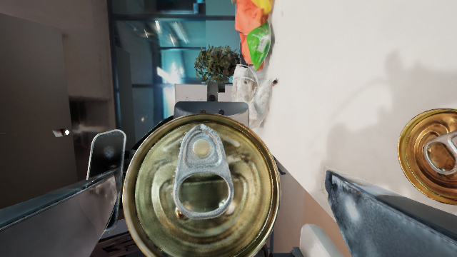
> is the gripper right of point (443, 119)
nope
> Tell me whether the hand should shift up or down, as the wrist camera sees it, to point at point (443, 119).
up
> Relative to where the hand is now, is point (433, 124) left or right?
right
> what's the in-plane offset to point (448, 152) from the tool tip's line
Roughly is fine.
5 inches to the right; 0 inches up
